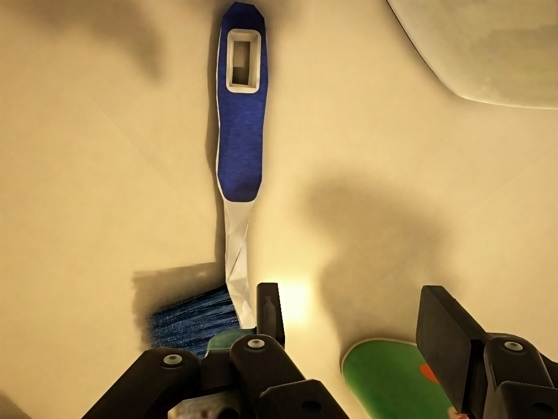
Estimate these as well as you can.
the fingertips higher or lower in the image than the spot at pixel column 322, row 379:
Higher.
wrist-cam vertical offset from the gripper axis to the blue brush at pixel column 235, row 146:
Up 3.6 centimeters.
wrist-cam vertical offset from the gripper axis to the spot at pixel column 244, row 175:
Up 2.0 centimeters.
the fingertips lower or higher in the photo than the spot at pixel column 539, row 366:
Higher.
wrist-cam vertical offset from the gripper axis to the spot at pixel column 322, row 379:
Down 11.7 centimeters.
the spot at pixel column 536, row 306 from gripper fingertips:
23.5 centimeters.
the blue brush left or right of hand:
Left.
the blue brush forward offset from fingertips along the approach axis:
11.7 centimeters.
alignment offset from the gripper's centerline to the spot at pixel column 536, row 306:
Right 15.7 centimeters, down 7.8 centimeters.
